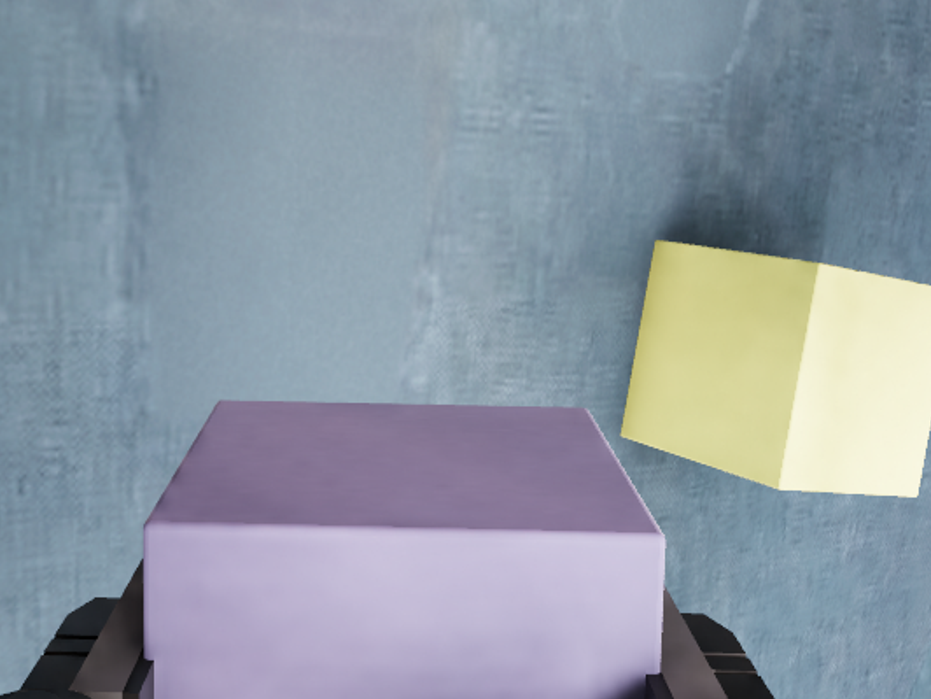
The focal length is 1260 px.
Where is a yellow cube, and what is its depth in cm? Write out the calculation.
Pixel: (856, 419)
Opposite edges: (765, 484), (805, 261)
Span in the image = √((805 − 765)² + (484 − 261)²) = 227 px
True span ≈ 7.0 cm
Depth = focal length × true span ÷ span in the image = 1260 × 7.0 ÷ 227 = 38.9 cm
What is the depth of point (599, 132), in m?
0.422
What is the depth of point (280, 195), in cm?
36.2
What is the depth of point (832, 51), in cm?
47.8
